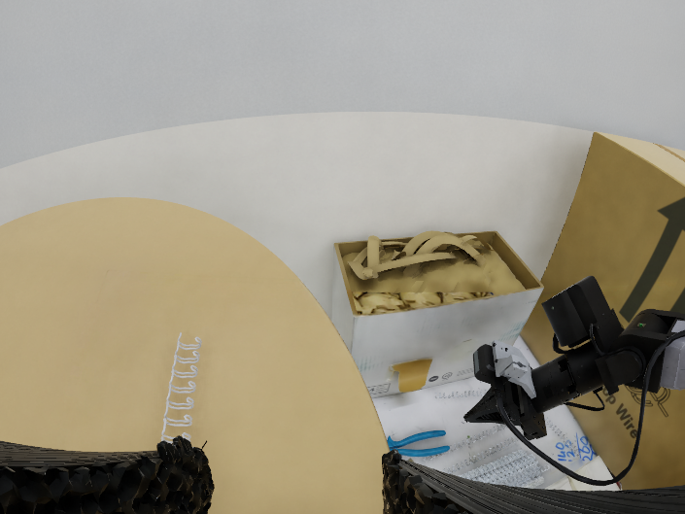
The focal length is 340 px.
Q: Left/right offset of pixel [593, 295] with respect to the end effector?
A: Right by 0.287 metres.
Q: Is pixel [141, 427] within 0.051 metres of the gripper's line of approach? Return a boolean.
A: False
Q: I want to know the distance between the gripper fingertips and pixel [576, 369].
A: 0.365 metres.
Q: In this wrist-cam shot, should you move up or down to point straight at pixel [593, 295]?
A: Up.
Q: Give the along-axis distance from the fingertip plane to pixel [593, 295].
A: 0.223 metres.
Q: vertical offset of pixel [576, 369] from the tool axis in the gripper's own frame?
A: Down by 0.059 metres.
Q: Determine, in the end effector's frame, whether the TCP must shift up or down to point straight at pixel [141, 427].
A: Down.
